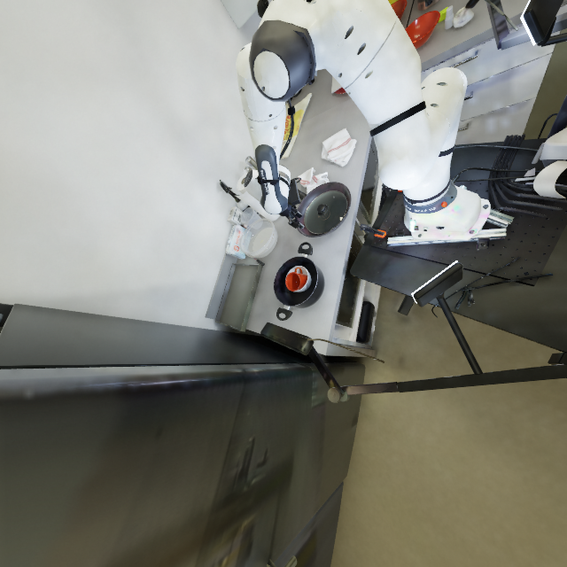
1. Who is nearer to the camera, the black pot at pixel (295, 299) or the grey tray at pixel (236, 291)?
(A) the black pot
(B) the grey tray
A
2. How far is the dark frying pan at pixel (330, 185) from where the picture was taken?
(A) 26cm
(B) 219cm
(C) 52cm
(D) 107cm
D
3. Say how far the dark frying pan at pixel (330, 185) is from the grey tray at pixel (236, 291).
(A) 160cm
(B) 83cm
B
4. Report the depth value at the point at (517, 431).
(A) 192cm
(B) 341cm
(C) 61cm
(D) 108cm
D
